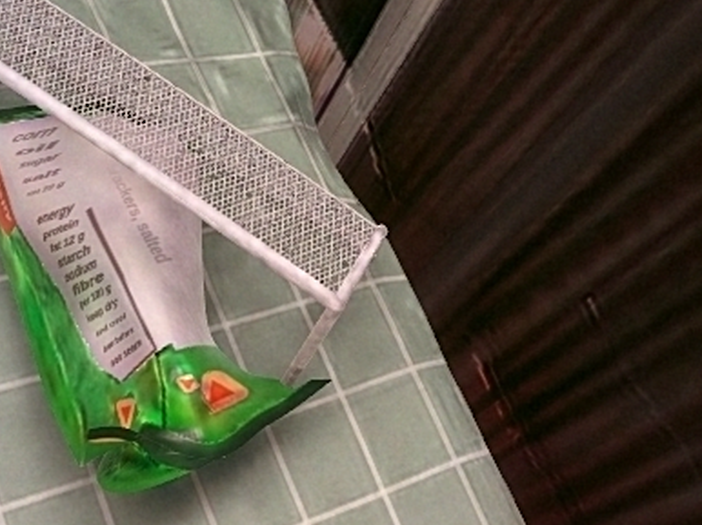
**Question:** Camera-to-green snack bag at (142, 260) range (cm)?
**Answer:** 41.5

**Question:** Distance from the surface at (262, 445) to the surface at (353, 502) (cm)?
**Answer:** 4.7

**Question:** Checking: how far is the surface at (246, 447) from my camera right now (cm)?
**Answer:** 46.5

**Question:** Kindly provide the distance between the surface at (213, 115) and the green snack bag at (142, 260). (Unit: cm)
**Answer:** 6.8

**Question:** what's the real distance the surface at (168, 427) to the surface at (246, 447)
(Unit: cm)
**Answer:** 8.5

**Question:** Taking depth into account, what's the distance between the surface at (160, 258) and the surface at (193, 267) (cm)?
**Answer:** 2.8

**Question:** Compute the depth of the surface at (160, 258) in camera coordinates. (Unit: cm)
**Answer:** 42.2

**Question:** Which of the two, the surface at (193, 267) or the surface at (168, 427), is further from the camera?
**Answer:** surface at (193, 267)

